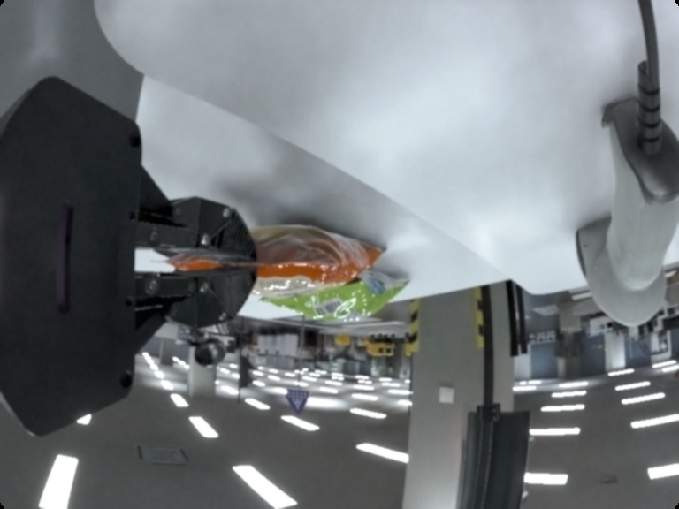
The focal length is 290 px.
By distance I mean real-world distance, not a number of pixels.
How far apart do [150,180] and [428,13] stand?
0.12 m

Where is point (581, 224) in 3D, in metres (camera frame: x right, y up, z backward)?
(0.194, 0.025, -0.175)

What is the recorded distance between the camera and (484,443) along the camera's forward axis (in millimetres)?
1027

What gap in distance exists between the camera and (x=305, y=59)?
0.08 meters

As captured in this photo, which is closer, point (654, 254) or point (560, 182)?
point (654, 254)

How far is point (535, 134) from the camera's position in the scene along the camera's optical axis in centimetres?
10.4

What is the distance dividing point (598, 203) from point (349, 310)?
0.961ft

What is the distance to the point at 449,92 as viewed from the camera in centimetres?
9.3

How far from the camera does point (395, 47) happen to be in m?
0.08

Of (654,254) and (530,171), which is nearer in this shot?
(654,254)

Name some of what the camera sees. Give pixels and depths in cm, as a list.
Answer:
- white barcode scanner (649, 200): 6.2 cm

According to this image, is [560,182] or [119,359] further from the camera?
[560,182]

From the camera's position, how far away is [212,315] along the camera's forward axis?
13.8cm

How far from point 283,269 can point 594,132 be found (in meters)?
0.20

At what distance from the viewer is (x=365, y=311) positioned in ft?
1.24

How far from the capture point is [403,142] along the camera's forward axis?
12.4cm

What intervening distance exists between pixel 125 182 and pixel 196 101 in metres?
0.11

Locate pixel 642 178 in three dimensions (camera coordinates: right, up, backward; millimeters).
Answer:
(108, 27, -60)
